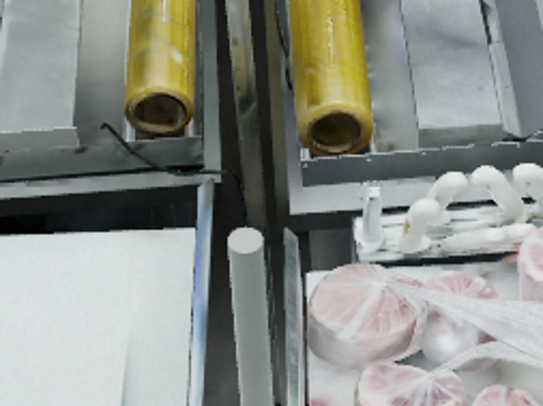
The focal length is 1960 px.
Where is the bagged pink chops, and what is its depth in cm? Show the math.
Position in the image: (359, 323)
Opposite edges: (306, 315), (536, 315)
Span in pixels = 536 − 306 = 230 px
True span ≈ 29.2 cm
Depth = focal length × true span / span in pixels = 1960 × 29.2 / 230 = 248.8 cm
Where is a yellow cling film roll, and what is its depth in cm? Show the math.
Position in the image: (344, 114)
Opposite edges: (292, 50), (364, 45)
Span in pixels = √((364 − 292)² + (50 − 45)²) = 72 px
True span ≈ 10.2 cm
Depth = focal length × true span / span in pixels = 1960 × 10.2 / 72 = 277.7 cm
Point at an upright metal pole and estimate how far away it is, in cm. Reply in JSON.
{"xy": [254, 368], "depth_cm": 167.9}
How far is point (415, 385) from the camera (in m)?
2.35
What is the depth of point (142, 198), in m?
2.75
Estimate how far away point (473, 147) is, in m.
2.68
